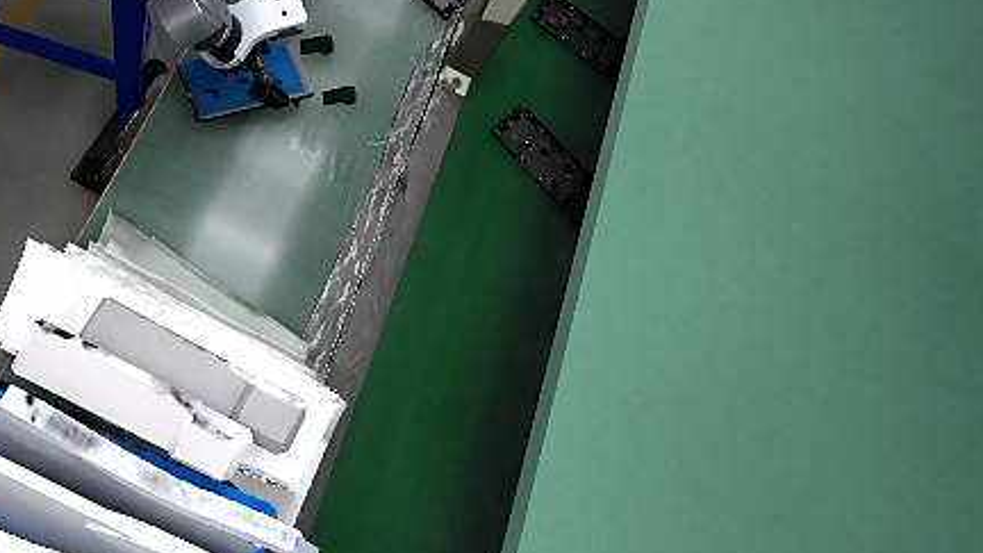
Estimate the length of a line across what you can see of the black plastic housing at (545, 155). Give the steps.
Real size ≈ 15.2 cm
Edge pixels: (507, 115), (582, 194)
Size in the image = √((582 - 507)² + (194 - 115)²) = 109 px
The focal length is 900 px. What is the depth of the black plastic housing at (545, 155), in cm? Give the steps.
Depth = focal length × real size / size in the image = 900 × 15.2 / 109 = 125.5 cm
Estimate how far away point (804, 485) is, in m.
0.584
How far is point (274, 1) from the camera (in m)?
0.962
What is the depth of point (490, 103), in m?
1.256
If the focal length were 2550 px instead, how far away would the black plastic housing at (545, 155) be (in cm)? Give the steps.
Depth = focal length × real size / size in the image = 2550 × 15.2 / 109 = 355.6 cm
